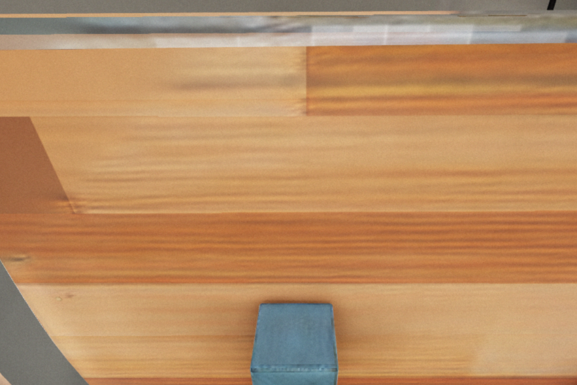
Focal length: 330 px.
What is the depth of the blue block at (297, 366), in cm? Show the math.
True size ≈ 2.8 cm
Endpoints: (250, 366), (338, 366)
Size in the image = 338 - 250 = 88 px
Distance from the camera = focal length · true size / size in the image = 330 · 2.8 / 88 = 10.5 cm
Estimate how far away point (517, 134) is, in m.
0.09
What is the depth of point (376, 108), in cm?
8.7
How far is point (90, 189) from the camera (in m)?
0.10
